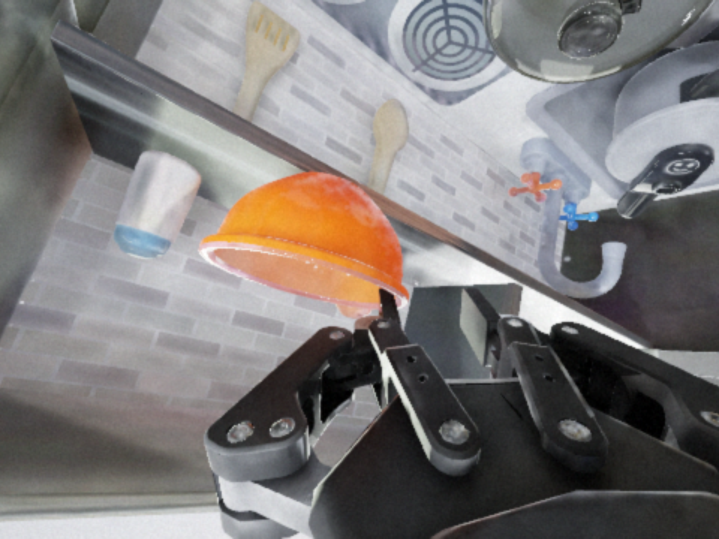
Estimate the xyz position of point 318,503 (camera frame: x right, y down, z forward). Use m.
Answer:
(-0.008, 0.045, 0.065)

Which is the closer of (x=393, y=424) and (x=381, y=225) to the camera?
(x=393, y=424)

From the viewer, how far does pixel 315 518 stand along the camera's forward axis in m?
0.063

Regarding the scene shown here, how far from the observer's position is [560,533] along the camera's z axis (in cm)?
3.4

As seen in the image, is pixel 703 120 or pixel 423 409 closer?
pixel 423 409

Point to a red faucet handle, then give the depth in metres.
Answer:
(535, 177), 0.400 metres

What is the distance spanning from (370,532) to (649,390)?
0.088 metres

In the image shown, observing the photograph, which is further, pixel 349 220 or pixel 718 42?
pixel 718 42

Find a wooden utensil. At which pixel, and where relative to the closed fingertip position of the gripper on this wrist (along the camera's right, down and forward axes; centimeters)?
[393,135], offset (0.2, -15.9, 18.2)

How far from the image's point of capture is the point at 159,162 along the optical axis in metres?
0.189

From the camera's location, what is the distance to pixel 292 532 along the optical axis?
79 mm

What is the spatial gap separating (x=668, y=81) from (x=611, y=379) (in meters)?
0.369

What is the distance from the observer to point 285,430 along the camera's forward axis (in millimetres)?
75

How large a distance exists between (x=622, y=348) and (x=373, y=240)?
0.312ft

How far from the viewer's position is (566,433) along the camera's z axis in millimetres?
68

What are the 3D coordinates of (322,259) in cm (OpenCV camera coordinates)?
(-1.4, -0.4, 12.8)

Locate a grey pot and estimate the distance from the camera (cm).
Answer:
[659,83], 32.4 cm

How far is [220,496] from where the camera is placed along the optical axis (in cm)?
8.0

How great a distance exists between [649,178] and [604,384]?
1.211ft

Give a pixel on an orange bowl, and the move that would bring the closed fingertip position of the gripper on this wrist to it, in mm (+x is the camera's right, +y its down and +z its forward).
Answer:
[342, 238], offset (-40, -31, -32)

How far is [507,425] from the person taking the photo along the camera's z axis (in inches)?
3.03
